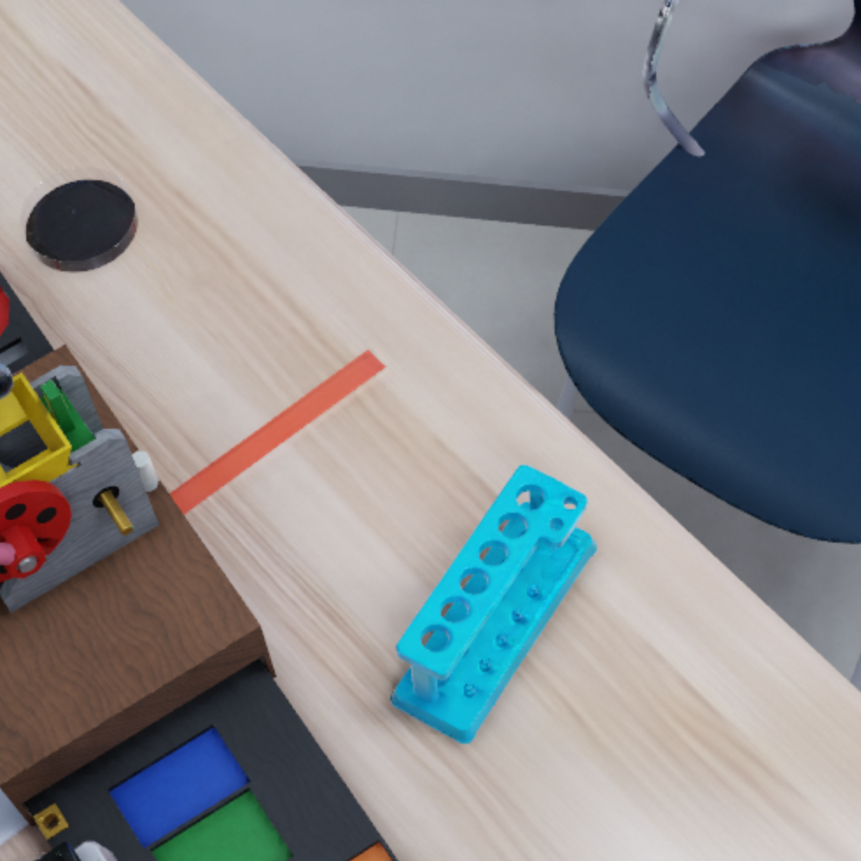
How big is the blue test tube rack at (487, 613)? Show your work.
True span ≈ 17.1 cm
Edges: (417, 718), (569, 486)
Span in the image = sqrt((569 - 417)^2 + (718 - 486)^2) = 277 px
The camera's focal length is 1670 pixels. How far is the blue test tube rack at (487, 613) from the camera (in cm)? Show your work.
Depth = focal length * true span / span in the image = 1670 * 17.1 / 277 = 103.1 cm
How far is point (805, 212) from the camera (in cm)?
156.3
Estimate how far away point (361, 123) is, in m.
2.021
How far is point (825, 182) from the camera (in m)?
1.575
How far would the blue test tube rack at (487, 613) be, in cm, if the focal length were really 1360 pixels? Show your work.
Depth = focal length * true span / span in the image = 1360 * 17.1 / 277 = 84.0 cm
